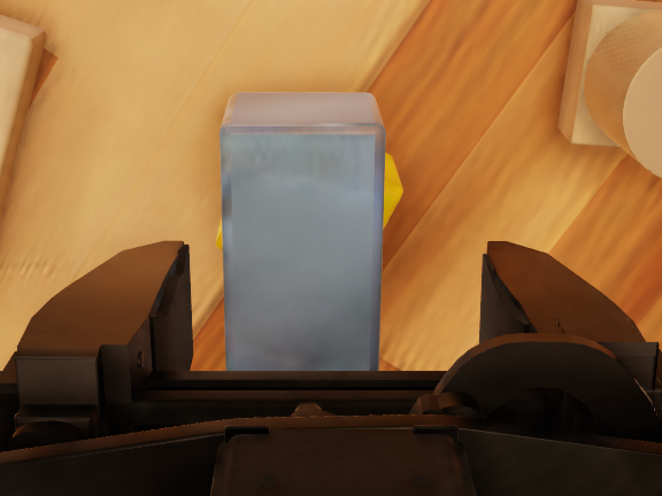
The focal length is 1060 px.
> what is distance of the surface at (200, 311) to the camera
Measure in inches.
around 10.3 inches
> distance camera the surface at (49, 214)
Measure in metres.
around 0.251 metres
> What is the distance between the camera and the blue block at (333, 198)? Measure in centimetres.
around 19.0 centimetres
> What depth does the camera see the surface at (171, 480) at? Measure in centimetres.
around 12.6 centimetres
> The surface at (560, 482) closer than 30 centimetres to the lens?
yes
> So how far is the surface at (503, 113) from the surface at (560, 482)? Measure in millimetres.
around 133 millimetres
